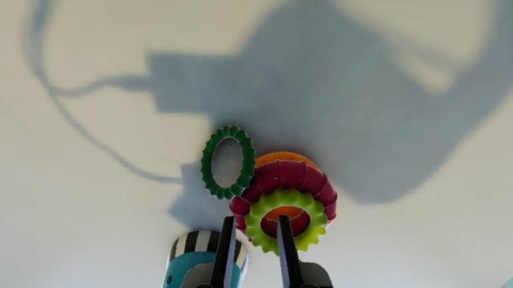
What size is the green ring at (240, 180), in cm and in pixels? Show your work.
True size ≈ 6.1 cm
Opposite edges: (228, 125), (228, 199)
Size in pixels = 199 - 125 = 74 px
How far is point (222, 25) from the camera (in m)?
0.123
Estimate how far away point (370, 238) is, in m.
0.211
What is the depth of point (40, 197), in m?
0.183
